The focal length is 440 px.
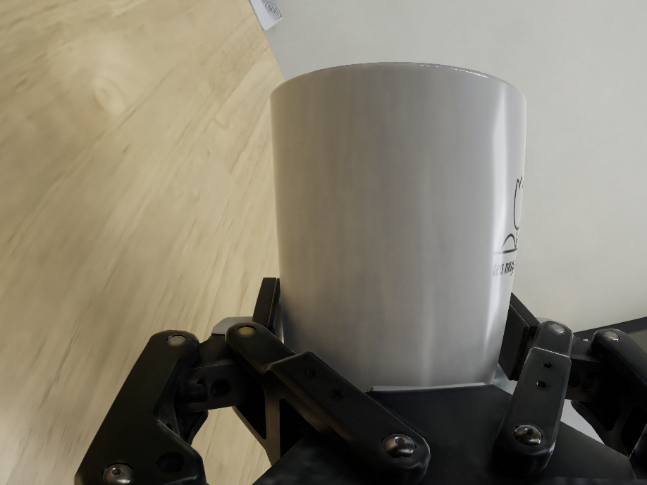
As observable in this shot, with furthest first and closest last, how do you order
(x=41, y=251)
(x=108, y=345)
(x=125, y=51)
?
(x=125, y=51) > (x=108, y=345) > (x=41, y=251)

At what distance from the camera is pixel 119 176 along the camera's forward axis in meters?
0.201

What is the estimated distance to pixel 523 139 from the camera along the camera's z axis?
11.6cm

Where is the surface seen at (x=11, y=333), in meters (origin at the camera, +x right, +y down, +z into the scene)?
(-0.111, 0.032, 0.125)

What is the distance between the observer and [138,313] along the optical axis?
0.196m

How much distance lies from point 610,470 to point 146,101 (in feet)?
0.871

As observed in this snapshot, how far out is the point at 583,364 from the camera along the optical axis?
11.1 centimetres

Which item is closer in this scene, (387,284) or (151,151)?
(387,284)

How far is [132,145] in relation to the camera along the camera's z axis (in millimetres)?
215

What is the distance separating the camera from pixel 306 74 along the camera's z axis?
109 mm

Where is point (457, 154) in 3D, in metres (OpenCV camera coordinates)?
(0.033, -0.021, 0.101)

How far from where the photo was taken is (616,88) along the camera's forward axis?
50.74 inches

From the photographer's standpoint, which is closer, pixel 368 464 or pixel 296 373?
pixel 368 464

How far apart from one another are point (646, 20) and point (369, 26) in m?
1.010

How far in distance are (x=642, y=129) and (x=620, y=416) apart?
180.0 cm

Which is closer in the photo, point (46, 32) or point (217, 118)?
point (46, 32)

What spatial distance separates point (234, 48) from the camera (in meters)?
0.373

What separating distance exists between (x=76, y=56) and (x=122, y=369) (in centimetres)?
15.6

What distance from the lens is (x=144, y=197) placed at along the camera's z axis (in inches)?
8.58

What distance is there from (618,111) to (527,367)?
5.681 ft

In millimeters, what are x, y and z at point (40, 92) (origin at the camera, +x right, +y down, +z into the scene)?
(-123, -68, 155)

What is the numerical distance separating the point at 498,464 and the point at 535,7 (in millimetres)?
1523

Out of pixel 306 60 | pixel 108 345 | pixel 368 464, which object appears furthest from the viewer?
pixel 306 60
